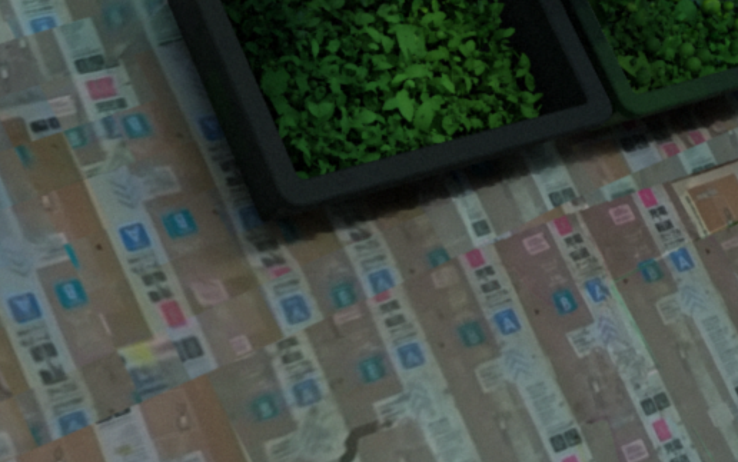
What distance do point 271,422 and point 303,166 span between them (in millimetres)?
204

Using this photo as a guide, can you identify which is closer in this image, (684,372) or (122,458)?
(122,458)

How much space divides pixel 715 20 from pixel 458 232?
0.363 meters

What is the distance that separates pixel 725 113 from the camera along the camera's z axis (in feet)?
4.985

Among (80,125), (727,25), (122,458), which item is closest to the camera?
(122,458)

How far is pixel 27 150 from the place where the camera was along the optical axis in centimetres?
123.1

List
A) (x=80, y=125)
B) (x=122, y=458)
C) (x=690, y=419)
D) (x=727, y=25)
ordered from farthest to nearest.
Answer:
(x=727, y=25) > (x=690, y=419) > (x=80, y=125) > (x=122, y=458)

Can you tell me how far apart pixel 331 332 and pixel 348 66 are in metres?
0.213

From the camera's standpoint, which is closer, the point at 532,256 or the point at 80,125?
the point at 80,125

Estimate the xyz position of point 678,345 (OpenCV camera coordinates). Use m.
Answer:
(0.263, 0.097, 1.394)

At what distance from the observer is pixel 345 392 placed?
49.39 inches

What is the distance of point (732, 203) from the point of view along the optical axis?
1480 millimetres

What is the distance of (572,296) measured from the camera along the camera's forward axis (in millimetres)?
1372

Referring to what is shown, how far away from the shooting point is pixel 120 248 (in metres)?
1.229

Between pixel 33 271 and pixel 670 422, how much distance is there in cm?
53.7

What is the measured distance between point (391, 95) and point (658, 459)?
37.0 centimetres

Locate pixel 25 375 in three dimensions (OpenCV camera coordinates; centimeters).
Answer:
(-24.4, 10.3, 116.2)

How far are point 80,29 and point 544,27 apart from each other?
38.2 cm

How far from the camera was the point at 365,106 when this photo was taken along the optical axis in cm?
136.1

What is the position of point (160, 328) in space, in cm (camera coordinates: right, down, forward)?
(-15.5, 7.2, 121.6)

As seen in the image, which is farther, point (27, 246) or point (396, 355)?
point (396, 355)

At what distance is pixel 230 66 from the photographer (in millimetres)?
1220

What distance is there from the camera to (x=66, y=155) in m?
1.242
